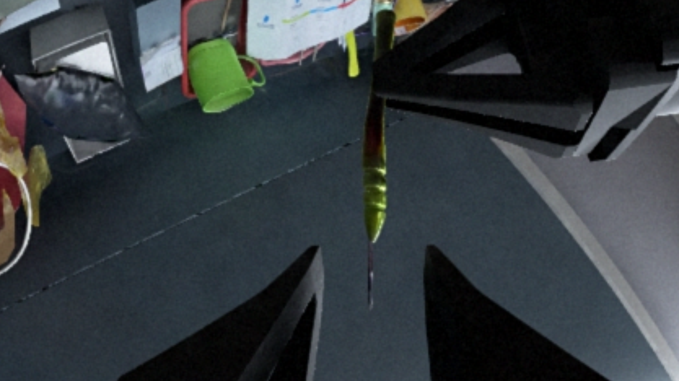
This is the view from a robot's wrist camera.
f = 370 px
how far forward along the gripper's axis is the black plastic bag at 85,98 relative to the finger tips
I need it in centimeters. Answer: 24.0 cm
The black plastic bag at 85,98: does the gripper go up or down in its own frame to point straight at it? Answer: down
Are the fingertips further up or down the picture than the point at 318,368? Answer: up
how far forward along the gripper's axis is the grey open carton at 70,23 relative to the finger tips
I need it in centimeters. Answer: 24.7 cm
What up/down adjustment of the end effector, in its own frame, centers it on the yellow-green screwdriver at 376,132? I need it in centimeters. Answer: up by 2.6 cm
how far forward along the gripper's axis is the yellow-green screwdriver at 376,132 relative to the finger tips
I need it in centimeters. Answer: 4.0 cm
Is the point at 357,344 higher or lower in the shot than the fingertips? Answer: lower
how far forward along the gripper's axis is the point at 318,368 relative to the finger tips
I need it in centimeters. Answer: 16.3 cm
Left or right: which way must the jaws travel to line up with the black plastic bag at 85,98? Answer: left
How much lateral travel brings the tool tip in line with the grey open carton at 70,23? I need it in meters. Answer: left by 0.339 m
